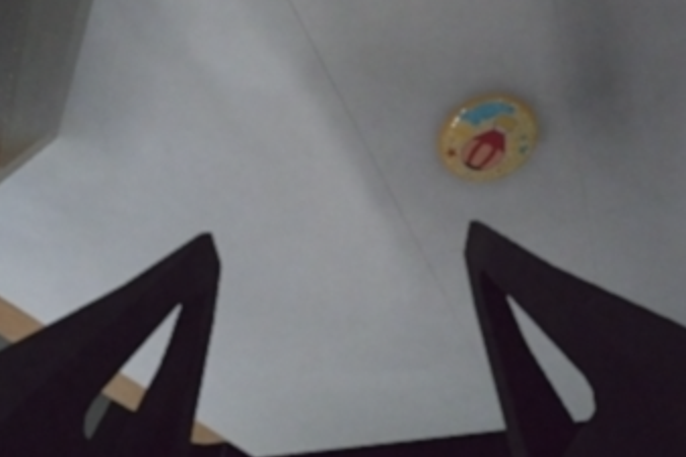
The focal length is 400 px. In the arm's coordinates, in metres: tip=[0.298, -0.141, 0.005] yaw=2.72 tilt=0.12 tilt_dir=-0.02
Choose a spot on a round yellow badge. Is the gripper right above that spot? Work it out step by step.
Round yellow badge: pixel (473, 133)
Going straight down, the gripper lands at: (358, 116)
Offset right in the image ≈ 0.050 m
Offset up in the image ≈ -0.005 m
Image right, in the arm's axes = (cos(yaw), sin(yaw)) = (cos(2.72), sin(2.72)) = (-0.912, 0.409)
Image up, in the arm's axes = (-sin(yaw), cos(yaw)) = (-0.409, -0.912)
Move = offset right · image right + offset up · image up = 0.050 · (-0.912, 0.409) + (-0.005) · (-0.409, -0.912) = (-0.044, 0.025) m
Target = tip + move = (0.298, -0.141) + (-0.044, 0.025) = (0.254, -0.116) m
Distance to move = √((-0.044)² + 0.025²) = 0.051 m
Lined up (within 0.02 m)? 0.051 ≥ 0.02, so no
